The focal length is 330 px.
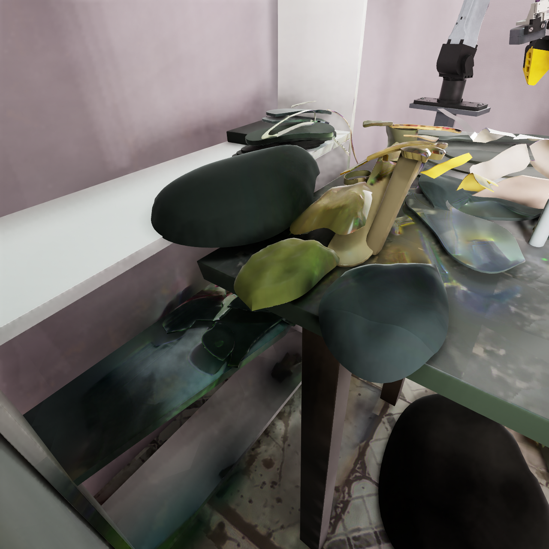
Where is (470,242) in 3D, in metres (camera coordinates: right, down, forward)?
(0.232, -0.038, 0.396)

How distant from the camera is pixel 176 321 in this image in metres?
0.758

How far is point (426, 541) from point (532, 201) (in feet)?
2.463

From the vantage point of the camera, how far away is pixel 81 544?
36.5 cm

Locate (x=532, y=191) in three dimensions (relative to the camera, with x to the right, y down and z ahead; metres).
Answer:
(0.323, -0.104, 0.419)

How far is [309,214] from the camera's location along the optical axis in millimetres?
428

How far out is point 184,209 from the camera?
407 mm

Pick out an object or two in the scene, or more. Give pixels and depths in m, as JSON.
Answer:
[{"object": "dark curved sheet", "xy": [392, 323], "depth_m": 0.273}]

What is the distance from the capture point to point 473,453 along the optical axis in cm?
85.8

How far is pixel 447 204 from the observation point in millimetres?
487

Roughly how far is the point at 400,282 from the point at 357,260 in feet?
0.270

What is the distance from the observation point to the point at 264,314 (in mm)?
787

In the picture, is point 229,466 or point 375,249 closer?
point 375,249

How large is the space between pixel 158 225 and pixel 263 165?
0.172m

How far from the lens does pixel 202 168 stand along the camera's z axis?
48.4 cm

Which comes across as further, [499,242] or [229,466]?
[229,466]

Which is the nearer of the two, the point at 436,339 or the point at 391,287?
the point at 436,339

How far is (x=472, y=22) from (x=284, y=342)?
3.609 feet
